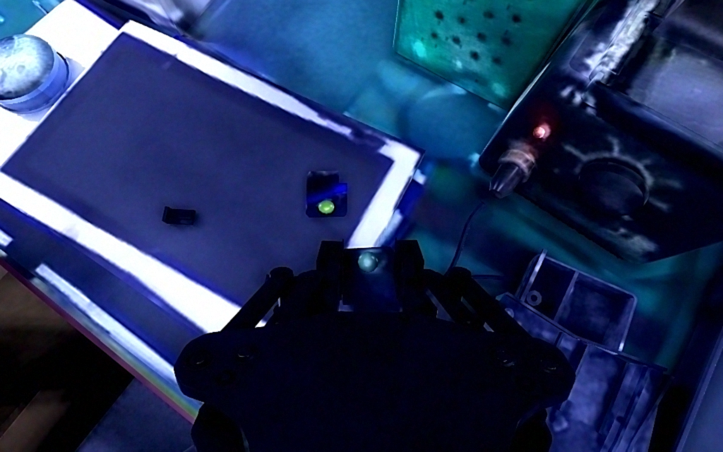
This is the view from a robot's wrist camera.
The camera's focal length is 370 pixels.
Depth to the circuit board near (x=326, y=189), please.
Maybe 23.1 cm.
Quick one: the black clip near (x=182, y=217) or the spot at (x=123, y=22), which is farther out from the camera?
The spot at (x=123, y=22) is further.
Find which of the spot at (x=354, y=289) and the spot at (x=25, y=82) lies farther from the camera.
The spot at (x=25, y=82) is more distant.
